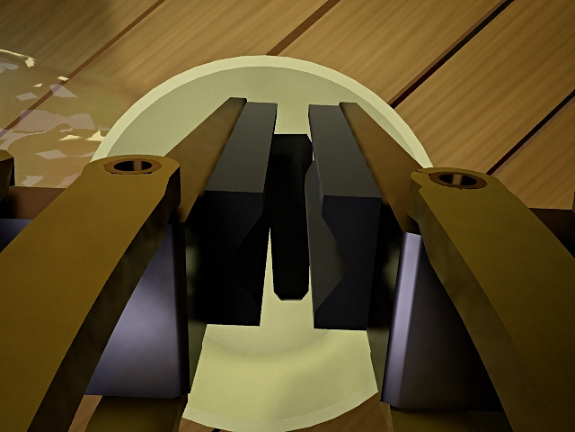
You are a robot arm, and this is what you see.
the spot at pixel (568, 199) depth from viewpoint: 7.9 in.
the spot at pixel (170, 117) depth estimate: 5.9 in.
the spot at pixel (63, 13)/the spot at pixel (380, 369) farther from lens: The spot at pixel (63, 13).
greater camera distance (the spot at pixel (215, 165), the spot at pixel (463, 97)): The spot at pixel (463, 97).
